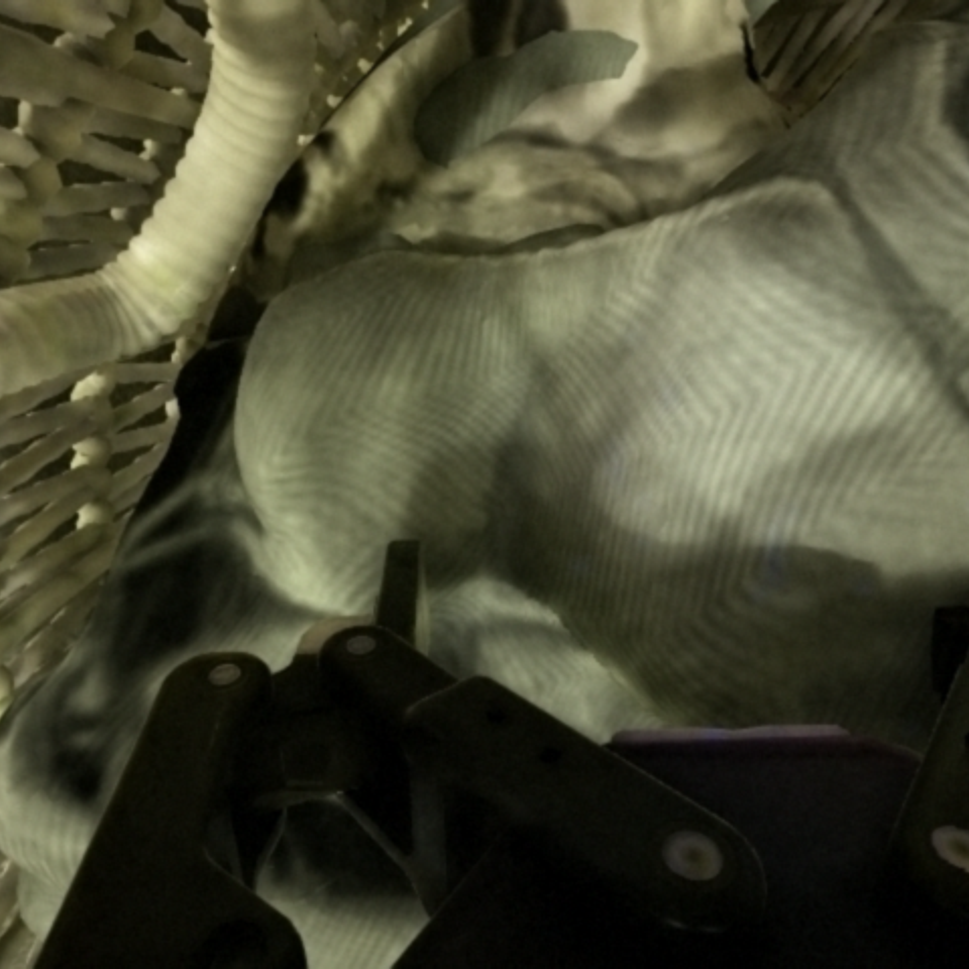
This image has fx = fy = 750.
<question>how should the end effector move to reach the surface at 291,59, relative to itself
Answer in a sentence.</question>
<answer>The arm brings its fingertips to the surface at 291,59 by translating the gripper 6.8 centimeters to the left, 10.1 centimeters up and 1.6 centimeters forward.</answer>
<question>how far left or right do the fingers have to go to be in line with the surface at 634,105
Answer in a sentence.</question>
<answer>In the left-right direction, the surface at 634,105 is displaced from the claw by 2.3 centimeters to the right.</answer>
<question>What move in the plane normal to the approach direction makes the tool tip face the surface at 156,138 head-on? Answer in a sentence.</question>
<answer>Along its own axes, the gripper should go toward the surface at 156,138 by 12.1 centimeters to the left and 9.1 centimeters up.</answer>
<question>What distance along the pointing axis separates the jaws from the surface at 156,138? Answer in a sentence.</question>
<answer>Along the tool axis, the surface at 156,138 sits beyond the tool tip by 7.8 centimeters.</answer>
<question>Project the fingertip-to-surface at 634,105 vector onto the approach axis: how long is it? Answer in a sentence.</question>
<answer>Depth-wise, along the approach, the surface at 634,105 lies in front of the fingers by 13.2 centimeters.</answer>
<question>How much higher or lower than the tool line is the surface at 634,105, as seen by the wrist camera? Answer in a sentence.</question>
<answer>In the wrist view, the vertical jog that puts the tool tip in line with the surface at 634,105 is 10.6 centimeters up.</answer>
